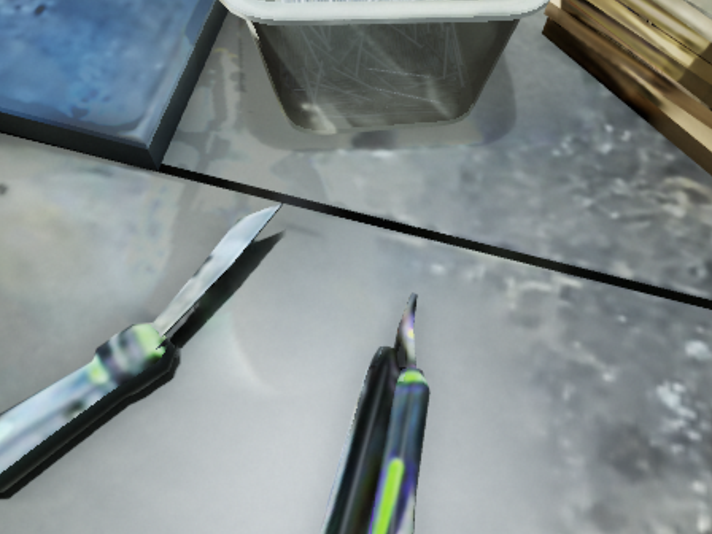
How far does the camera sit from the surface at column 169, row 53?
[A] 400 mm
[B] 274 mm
[B]
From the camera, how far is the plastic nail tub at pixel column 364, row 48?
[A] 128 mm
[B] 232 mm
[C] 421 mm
[B]
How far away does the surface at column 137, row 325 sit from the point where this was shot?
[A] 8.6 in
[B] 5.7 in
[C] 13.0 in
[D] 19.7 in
[A]
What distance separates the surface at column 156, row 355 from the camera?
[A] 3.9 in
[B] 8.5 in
[B]
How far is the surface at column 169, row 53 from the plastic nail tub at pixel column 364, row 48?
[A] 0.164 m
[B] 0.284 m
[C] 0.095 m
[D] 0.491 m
[C]
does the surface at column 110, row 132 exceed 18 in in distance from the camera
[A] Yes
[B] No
[B]
